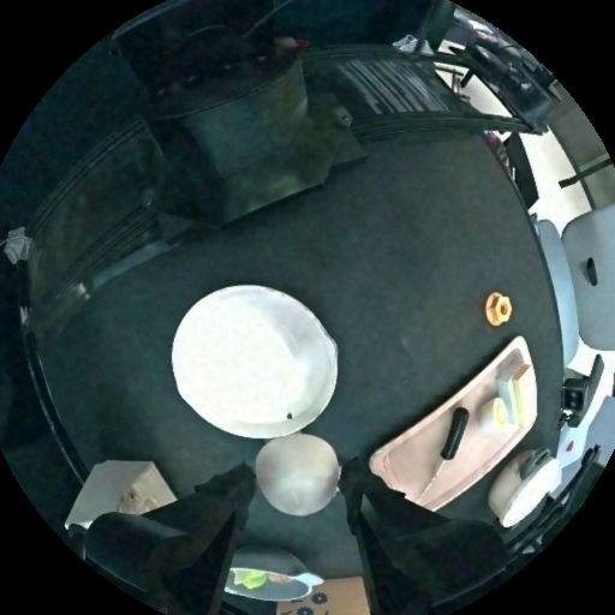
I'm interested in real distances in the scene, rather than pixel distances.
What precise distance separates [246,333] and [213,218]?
0.092 meters

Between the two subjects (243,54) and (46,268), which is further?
(46,268)

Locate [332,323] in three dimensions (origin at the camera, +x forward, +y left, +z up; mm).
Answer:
(187, -20, -13)

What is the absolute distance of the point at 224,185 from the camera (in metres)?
0.158

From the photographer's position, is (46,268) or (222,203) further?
(46,268)

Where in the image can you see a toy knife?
(452,448)

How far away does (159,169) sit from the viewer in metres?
0.157

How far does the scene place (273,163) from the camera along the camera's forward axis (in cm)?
15.9

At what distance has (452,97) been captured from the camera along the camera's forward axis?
0.635 feet

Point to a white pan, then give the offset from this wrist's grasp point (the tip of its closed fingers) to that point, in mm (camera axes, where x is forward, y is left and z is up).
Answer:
(250, 335), offset (85, 39, 53)

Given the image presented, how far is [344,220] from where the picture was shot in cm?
18.9

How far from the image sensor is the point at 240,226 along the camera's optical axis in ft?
0.615

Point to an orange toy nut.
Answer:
(495, 311)

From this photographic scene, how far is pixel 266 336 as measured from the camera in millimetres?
174

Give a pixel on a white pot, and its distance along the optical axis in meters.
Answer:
(501, 487), 0.162 meters

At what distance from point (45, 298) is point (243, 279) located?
0.960ft

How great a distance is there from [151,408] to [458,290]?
322mm

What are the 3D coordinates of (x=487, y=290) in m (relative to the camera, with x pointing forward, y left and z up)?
(0.189, -0.184, 0.018)

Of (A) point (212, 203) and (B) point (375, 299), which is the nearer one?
(A) point (212, 203)

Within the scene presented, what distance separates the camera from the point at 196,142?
0.111 meters

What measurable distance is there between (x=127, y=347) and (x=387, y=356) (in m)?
0.248
